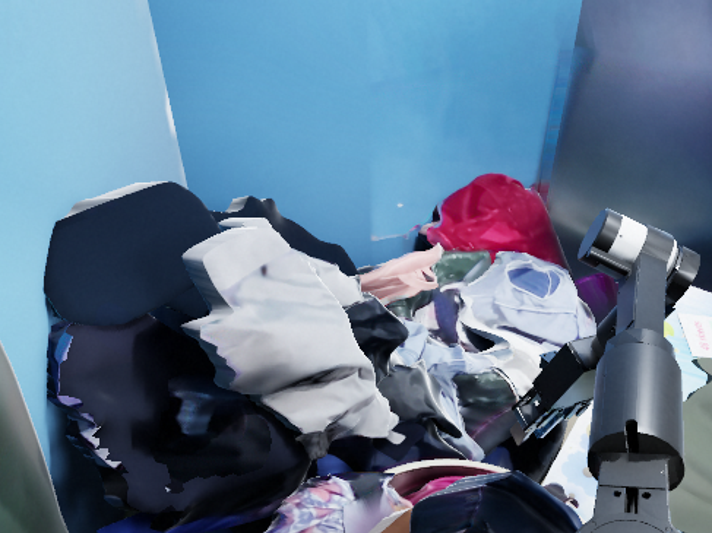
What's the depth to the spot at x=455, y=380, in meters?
1.58 meters.
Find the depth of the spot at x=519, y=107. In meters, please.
Close to 1.78 meters.
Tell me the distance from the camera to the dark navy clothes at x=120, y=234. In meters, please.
Close to 1.17 meters.
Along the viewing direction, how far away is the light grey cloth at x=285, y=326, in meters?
The camera is 1.03 meters from the light grey cloth at x=285, y=326.
